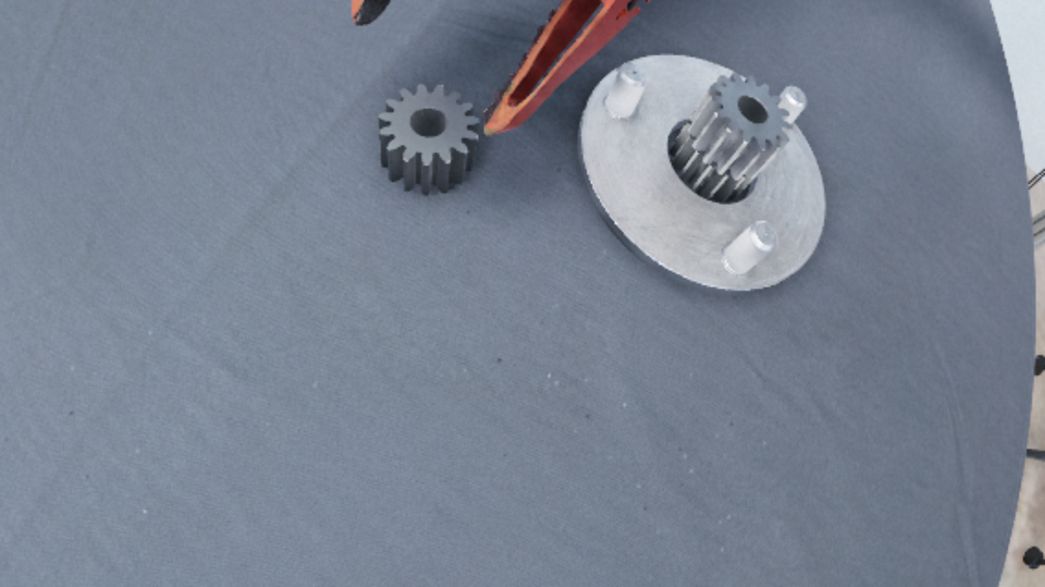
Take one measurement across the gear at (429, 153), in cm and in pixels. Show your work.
Actual span ≈ 4.2 cm
Edge pixels: (429, 93), (429, 192)
Span in the image = 192 − 93 = 99 px
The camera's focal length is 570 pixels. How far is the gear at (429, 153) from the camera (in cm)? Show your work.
Distance from the camera = focal length × actual span ÷ span in the image = 570 × 4.2 ÷ 99 = 24.2 cm
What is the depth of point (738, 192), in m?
0.256
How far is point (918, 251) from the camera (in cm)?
26.4
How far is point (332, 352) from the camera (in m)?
0.210
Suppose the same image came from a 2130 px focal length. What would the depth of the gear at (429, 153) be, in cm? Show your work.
Distance from the camera = focal length × actual span ÷ span in the image = 2130 × 4.2 ÷ 99 = 90.4 cm
